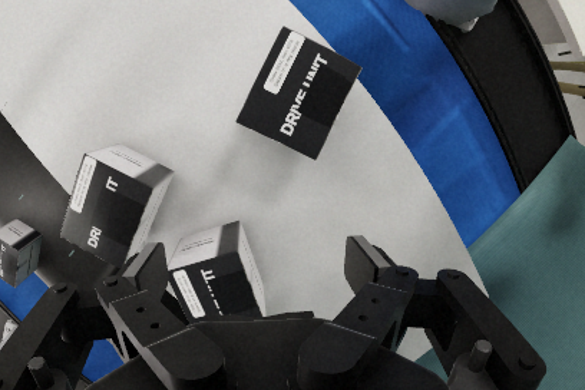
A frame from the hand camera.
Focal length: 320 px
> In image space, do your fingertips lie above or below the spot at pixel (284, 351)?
above
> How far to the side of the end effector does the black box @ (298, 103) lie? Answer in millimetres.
right by 23
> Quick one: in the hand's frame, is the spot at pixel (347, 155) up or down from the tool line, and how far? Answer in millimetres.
up by 39
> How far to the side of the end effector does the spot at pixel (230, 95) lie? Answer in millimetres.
left by 16
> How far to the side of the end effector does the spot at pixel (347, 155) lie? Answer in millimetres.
right by 67
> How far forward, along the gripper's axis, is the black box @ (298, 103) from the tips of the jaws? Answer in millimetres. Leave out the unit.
24
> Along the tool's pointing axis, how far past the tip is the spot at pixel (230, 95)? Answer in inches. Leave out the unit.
3.1
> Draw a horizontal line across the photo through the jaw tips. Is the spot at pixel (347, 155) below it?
no
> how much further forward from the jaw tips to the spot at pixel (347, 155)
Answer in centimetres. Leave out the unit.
7.9
